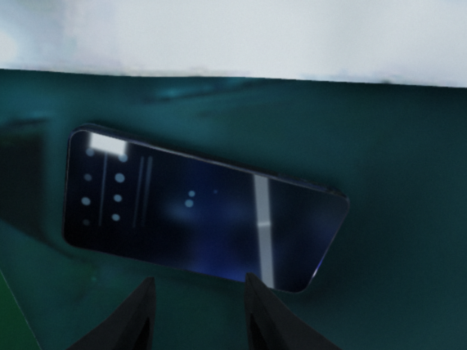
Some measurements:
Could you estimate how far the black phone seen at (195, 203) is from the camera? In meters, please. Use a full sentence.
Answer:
The black phone seen at (195, 203) appears at a camera distance of 0.164 meters.
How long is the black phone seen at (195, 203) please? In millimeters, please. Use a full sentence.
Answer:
The real-world length of the black phone seen at (195, 203) comes to approximately 162 millimeters.
